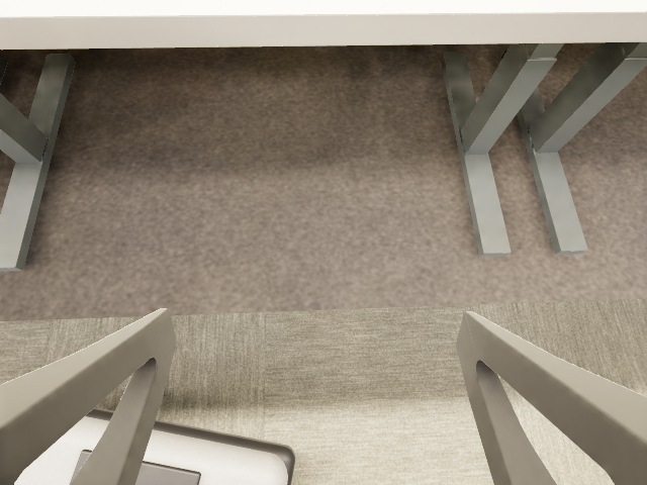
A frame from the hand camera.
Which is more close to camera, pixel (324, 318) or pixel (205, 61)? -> pixel (324, 318)
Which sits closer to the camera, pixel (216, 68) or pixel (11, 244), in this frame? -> pixel (11, 244)
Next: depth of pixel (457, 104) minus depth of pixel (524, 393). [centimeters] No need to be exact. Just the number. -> 103
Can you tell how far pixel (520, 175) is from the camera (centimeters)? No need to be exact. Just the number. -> 107
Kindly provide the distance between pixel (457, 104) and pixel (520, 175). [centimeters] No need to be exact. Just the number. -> 27
